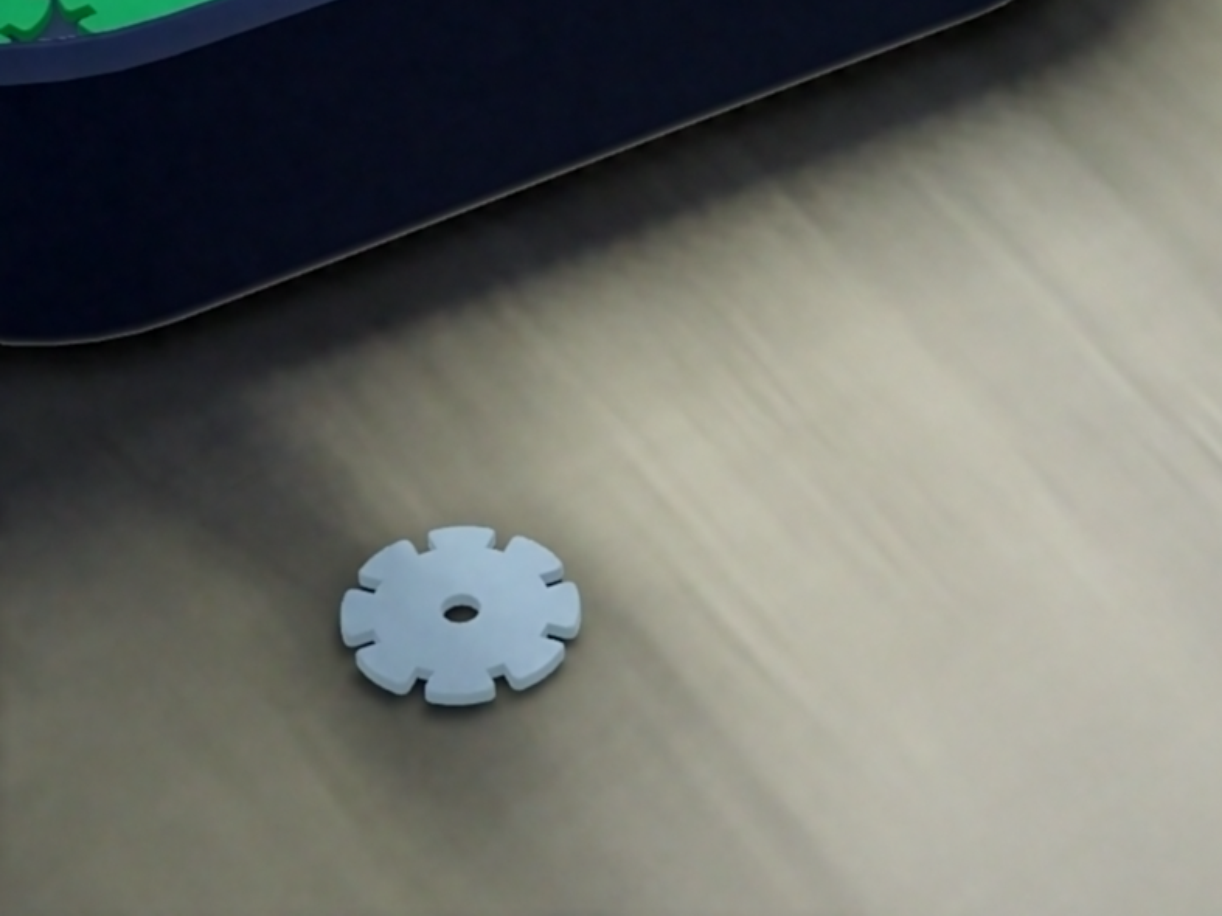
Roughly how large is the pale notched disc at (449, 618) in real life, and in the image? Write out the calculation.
Real size ≈ 2.8 cm
Opposite edges: (375, 642), (565, 582)
Size in the image = √((565 - 375)² + (642 - 582)²) = 199 px
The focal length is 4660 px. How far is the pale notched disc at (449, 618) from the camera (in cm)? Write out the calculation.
Distance = focal length · real size / size in the image = 4660 · 2.8 / 199 = 65.6 cm
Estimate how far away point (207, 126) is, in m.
0.661
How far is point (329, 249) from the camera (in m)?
0.696
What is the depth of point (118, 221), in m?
0.666
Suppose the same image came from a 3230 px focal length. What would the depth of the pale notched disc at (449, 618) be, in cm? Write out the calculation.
Distance = focal length · real size / size in the image = 3230 · 2.8 / 199 = 45.4 cm
